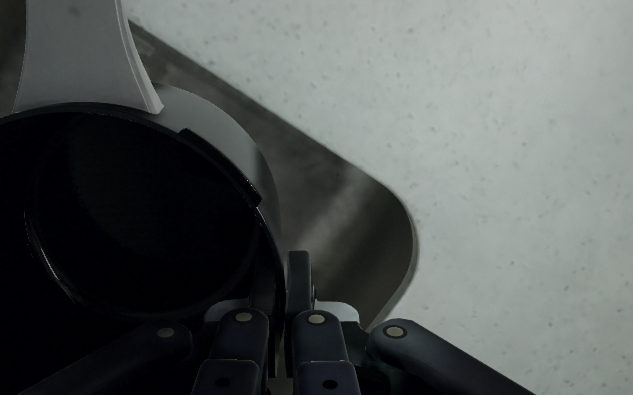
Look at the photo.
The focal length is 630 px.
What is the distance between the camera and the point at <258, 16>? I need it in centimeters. I'd say 27.3cm.
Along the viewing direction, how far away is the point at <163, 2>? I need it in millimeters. About 268mm.
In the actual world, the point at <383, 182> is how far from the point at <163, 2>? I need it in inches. Just about 5.1in.
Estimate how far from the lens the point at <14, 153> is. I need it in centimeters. Maybe 22.6cm.
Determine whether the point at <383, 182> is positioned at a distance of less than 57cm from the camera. Yep
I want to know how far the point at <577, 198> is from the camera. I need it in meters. Depth: 0.308m.
